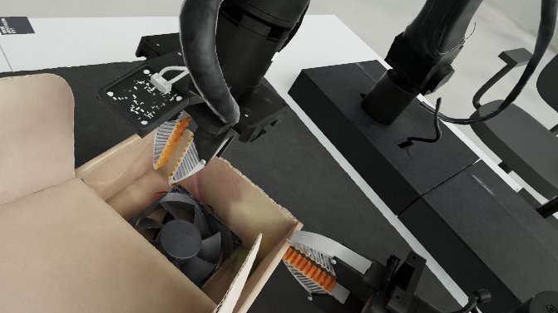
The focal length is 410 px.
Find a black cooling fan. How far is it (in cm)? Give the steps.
Location: (188, 242)
Edge pixels: (155, 201), (224, 265)
Size in the image = √((224 − 155)² + (265 − 201)²) = 94 px
True size ≈ 9.4 cm
Depth = focal length × true size ÷ size in the image = 410 × 9.4 ÷ 94 = 41.0 cm
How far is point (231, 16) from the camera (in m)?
0.252
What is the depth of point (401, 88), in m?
0.611
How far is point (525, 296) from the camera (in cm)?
50.5
